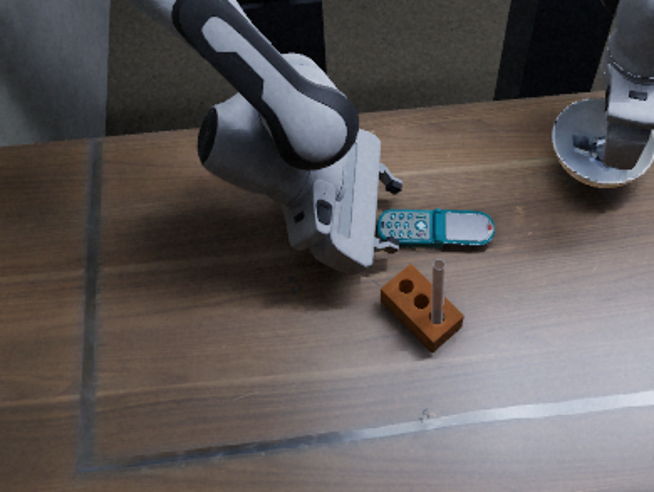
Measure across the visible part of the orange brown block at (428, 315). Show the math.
Real span ≈ 10.4 cm
Edges: (391, 278), (450, 337)
Apparent span = √((450 − 391)² + (337 − 278)²) = 83 px
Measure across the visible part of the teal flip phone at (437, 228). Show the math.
Real span ≈ 15.8 cm
Edges: (377, 228), (494, 228)
Apparent span = 494 − 377 = 117 px
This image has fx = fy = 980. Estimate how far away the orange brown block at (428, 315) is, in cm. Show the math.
Distance from the camera = focal length × real span / apparent span = 980 × 10.4 / 83 = 122.8 cm
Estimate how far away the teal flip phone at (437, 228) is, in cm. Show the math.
Distance from the camera = focal length × real span / apparent span = 980 × 15.8 / 117 = 132.3 cm
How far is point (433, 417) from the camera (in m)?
1.210
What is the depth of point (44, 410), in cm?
122.6
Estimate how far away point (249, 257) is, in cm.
133.3
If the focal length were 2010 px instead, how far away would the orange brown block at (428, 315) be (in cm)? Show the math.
Distance from the camera = focal length × real span / apparent span = 2010 × 10.4 / 83 = 251.9 cm
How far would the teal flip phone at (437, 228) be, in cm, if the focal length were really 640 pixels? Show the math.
Distance from the camera = focal length × real span / apparent span = 640 × 15.8 / 117 = 86.4 cm
